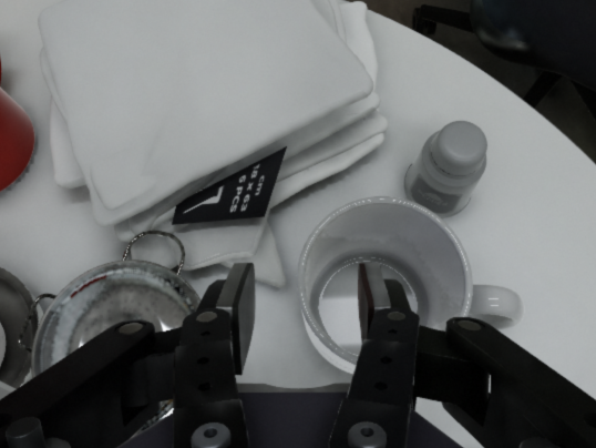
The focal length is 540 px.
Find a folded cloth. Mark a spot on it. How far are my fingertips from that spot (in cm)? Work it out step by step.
Where the fingertips would meet: at (307, 285), depth ≈ 19.0 cm
Folded cloth: at (195, 31), depth ≈ 32.0 cm
Forward = object depth − fingertip depth = 32.0 − 19.0 = 13.0 cm
Right of the fingertips ≈ -7.1 cm
Down from the fingertips ≈ -13.2 cm
Straight-line distance = √(forward² + right² + down²) = √(13.0² + (-7.1)² + (-13.2)²) = 19.8 cm
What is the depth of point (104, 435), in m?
0.123
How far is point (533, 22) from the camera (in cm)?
68.8
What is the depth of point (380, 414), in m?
0.094
